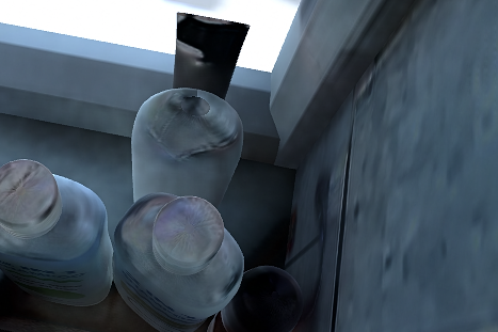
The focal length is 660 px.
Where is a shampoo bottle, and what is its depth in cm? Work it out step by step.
Location: (154, 273)
Edge pixels: (131, 205), (216, 313)
Size in pixels = √((216 − 131)² + (313 − 205)²) = 137 px
True size ≈ 6.3 cm
Distance = focal length × true size / size in pixels = 660 × 6.3 / 137 = 30.4 cm
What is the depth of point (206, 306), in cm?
29.6
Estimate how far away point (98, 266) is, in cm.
34.7
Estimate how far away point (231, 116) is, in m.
0.322
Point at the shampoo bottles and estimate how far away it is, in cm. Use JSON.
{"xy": [30, 207], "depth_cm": 27.0}
